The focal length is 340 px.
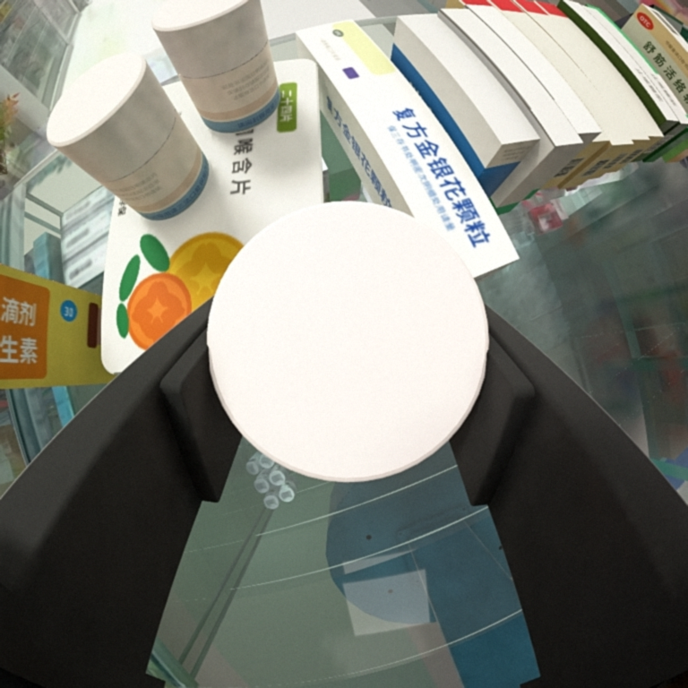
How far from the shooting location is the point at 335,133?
0.18 m

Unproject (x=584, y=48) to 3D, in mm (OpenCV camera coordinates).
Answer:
(168, -206, 125)

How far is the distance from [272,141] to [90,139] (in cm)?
8.5

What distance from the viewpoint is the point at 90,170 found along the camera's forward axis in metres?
0.08

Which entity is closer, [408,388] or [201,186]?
[408,388]

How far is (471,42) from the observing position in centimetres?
10.2

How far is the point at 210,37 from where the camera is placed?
2.85 inches

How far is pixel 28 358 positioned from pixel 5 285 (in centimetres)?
3.1

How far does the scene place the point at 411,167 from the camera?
13.1cm

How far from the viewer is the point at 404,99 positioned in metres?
0.13

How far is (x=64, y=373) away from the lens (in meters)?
0.12

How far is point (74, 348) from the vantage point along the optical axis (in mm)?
125

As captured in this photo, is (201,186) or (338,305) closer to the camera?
(338,305)

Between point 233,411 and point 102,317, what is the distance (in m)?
0.13

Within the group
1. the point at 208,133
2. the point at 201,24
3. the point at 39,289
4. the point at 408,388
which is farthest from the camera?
the point at 208,133

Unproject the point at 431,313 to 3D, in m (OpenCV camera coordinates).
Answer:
(0.012, -0.004, 0.044)

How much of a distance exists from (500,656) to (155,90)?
1.915ft

